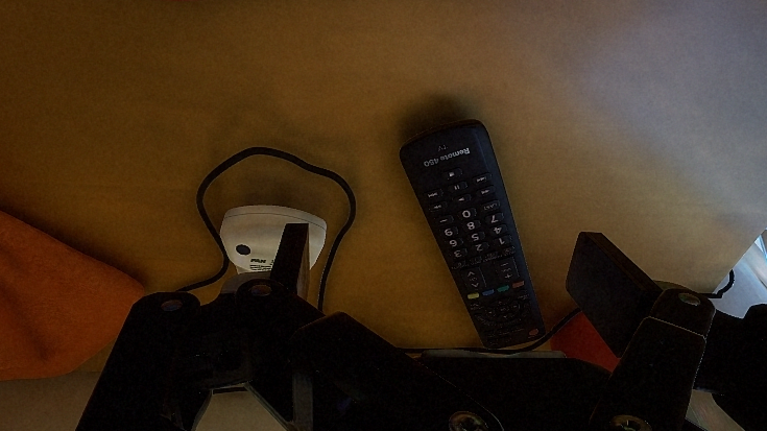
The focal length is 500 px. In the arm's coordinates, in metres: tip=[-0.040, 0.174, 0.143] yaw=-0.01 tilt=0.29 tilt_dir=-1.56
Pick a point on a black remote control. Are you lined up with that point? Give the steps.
Black remote control: pixel (471, 232)
Going straight down, the gripper lands at: (404, 73)
Error right in the picture ≈ 0.052 m
Error up in the picture ≈ -0.092 m
Picture right, in the arm's axes = (cos(yaw), sin(yaw)) = (cos(-0.01), sin(-0.01)) = (1.000, -0.010)
Picture up, in the arm's axes = (-sin(yaw), cos(yaw)) = (0.010, 1.000)
Move = error right * picture right + error up * picture up = 0.052 * (1.000, -0.010) + (-0.092) * (0.010, 1.000) = (0.051, -0.093) m
Target = tip + move = (-0.040, 0.174) + (0.051, -0.093) = (0.011, 0.081) m
Distance to move = sqrt(0.051^2 + (-0.093)^2) = 0.106 m
Lined up (within 0.02 m)? 0.106 >= 0.02, so no
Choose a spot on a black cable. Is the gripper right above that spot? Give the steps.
Black cable: pixel (198, 195)
Going straight down, the gripper lands at: (404, 73)
Error right in the picture ≈ -0.113 m
Error up in the picture ≈ -0.064 m
Picture right, in the arm's axes = (cos(yaw), sin(yaw)) = (cos(-0.01), sin(-0.01)) = (1.000, -0.010)
Picture up, in the arm's axes = (-sin(yaw), cos(yaw)) = (0.010, 1.000)
Move = error right * picture right + error up * picture up = -0.113 * (1.000, -0.010) + (-0.064) * (0.010, 1.000) = (-0.114, -0.063) m
Target = tip + move = (-0.040, 0.174) + (-0.114, -0.063) = (-0.154, 0.111) m
Distance to move = sqrt((-0.114)^2 + (-0.063)^2) = 0.130 m
Lined up (within 0.02 m)? 0.130 >= 0.02, so no
